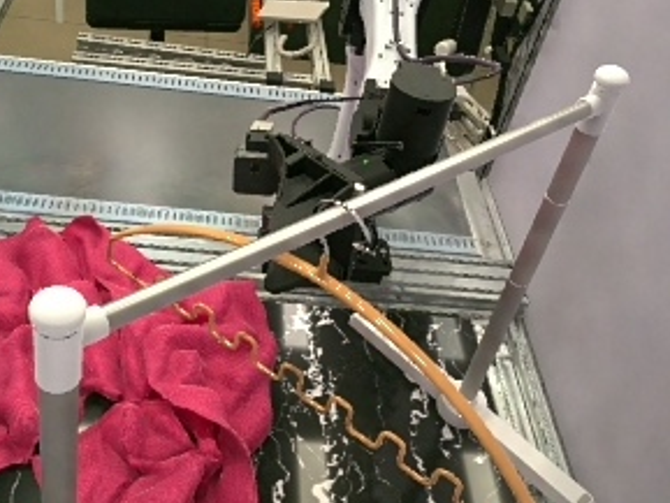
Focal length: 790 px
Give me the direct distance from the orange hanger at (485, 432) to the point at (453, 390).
about 0.03 metres
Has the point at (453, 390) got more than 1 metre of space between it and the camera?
nope
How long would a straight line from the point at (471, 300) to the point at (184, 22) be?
about 1.40 metres
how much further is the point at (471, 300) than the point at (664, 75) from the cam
about 0.29 metres
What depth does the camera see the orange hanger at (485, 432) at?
about 0.56 metres
